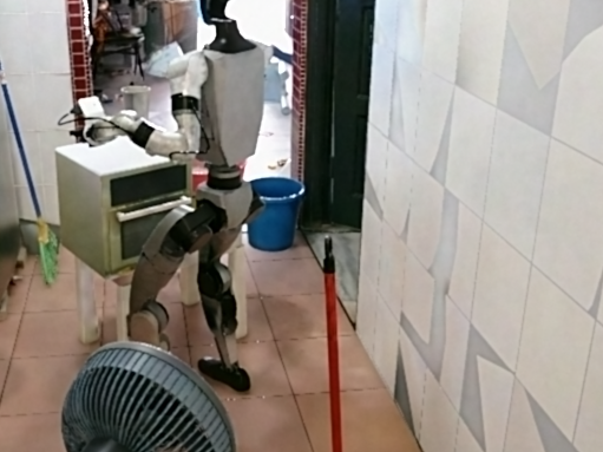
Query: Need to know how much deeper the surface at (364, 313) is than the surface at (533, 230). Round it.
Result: 1.1 m
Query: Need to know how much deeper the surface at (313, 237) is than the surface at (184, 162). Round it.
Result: 1.7 m
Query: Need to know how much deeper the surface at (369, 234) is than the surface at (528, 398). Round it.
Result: 0.9 m
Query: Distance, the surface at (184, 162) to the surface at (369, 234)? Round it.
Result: 0.9 m
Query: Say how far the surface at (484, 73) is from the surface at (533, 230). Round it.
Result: 0.4 m
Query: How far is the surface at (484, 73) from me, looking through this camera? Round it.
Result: 1.6 m
